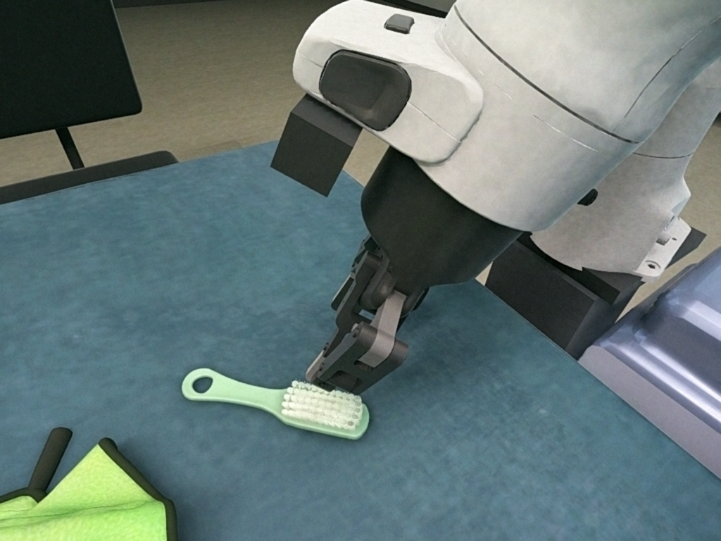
Question: Depth to the light green brush seen at (322, 412), please. Give it in metres. Leave out the unit.
Answer: 0.34

Question: Depth-wise, which is further back, the point at (310, 273) or the point at (272, 345)?
Answer: point at (310, 273)

Question: Find the depth of the point at (591, 186). Give it in metres. Leave out the unit.
Answer: 0.16

